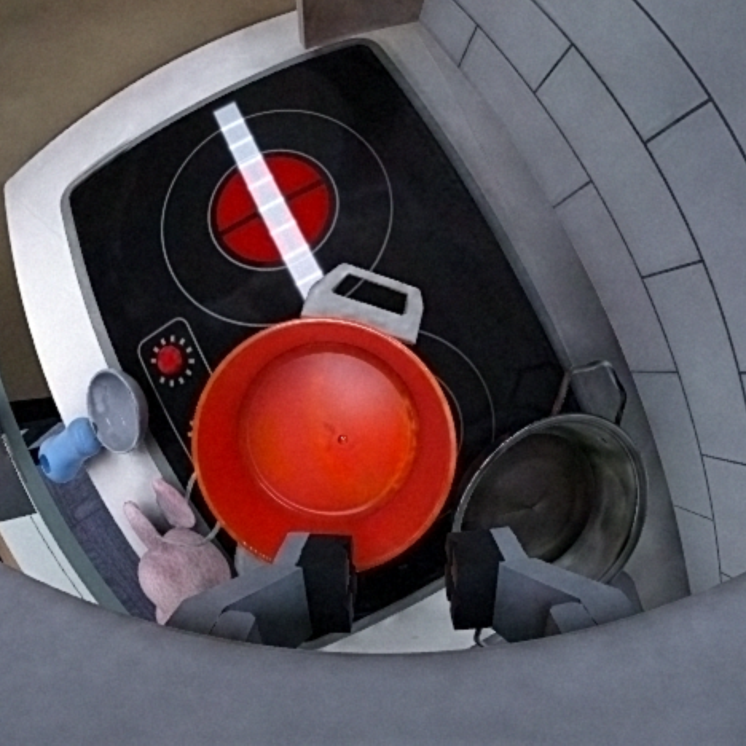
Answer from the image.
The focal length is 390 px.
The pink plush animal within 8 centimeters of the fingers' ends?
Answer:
nope
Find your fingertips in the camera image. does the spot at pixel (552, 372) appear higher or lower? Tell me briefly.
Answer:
In the camera image, the spot at pixel (552, 372) appears higher than the fingertips.
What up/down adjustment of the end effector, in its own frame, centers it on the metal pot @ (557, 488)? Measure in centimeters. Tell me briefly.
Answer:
Move 2.0 centimeters down.
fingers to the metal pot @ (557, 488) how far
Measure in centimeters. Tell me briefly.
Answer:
Looks like 11.6 centimeters.
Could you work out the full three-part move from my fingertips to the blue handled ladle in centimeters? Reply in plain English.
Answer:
About 12.0 centimeters to the left, 2.5 centimeters up and 6.0 centimeters forward.
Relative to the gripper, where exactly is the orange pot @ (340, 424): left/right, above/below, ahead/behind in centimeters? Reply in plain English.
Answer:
2.3 centimeters to the left, 1.7 centimeters up and 7.0 centimeters forward, gripper frame.
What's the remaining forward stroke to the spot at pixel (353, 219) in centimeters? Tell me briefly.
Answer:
About 8.0 centimeters.
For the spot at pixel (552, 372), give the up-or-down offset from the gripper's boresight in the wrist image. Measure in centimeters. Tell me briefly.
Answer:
About 3.7 centimeters up.
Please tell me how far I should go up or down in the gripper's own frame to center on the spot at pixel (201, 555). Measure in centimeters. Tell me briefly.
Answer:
About 3.7 centimeters down.
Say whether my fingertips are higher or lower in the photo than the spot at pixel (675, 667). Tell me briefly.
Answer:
In the photo, the fingertips appear higher than the spot at pixel (675, 667).
